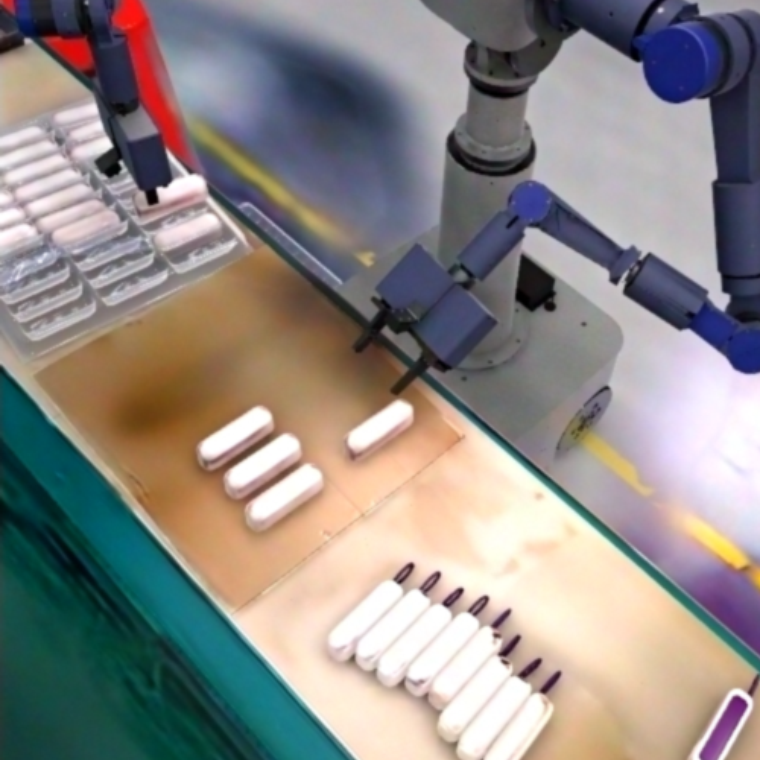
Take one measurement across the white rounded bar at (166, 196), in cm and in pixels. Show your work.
True span ≈ 10.8 cm
Edge pixels: (133, 208), (206, 184)
Span in the image = √((206 - 133)² + (208 - 184)²) = 77 px
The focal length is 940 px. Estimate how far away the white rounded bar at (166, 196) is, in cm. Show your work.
Depth = focal length · true span / span in the image = 940 · 10.8 / 77 = 131.8 cm
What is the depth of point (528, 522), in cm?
122.6
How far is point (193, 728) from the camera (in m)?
1.05
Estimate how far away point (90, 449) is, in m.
1.23
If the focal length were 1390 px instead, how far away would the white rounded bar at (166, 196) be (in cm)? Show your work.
Depth = focal length · true span / span in the image = 1390 · 10.8 / 77 = 195.0 cm
